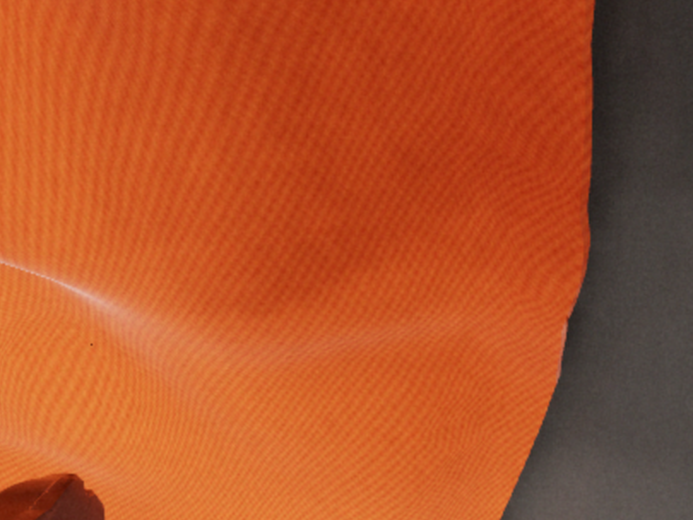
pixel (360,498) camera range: 20.8 centimeters
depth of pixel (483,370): 18.9 centimeters
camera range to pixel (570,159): 14.3 centimeters
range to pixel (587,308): 18.6 centimeters
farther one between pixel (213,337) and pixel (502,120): pixel (213,337)
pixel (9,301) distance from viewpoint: 20.1 centimeters
